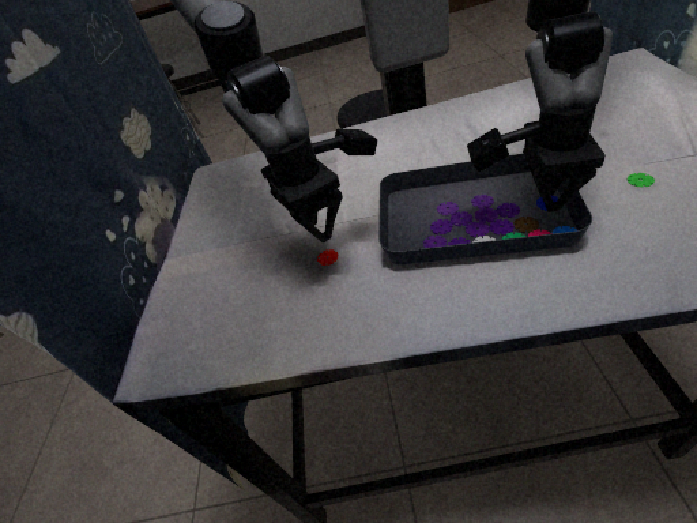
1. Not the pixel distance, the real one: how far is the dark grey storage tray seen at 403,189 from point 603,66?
31.5cm
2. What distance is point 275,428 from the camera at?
122.2cm
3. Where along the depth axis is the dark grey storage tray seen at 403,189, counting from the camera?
66.8cm
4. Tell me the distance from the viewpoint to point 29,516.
120.1cm
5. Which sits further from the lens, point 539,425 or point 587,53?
point 539,425
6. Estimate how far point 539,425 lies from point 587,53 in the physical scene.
95.9cm
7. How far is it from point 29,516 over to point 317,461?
90.4cm
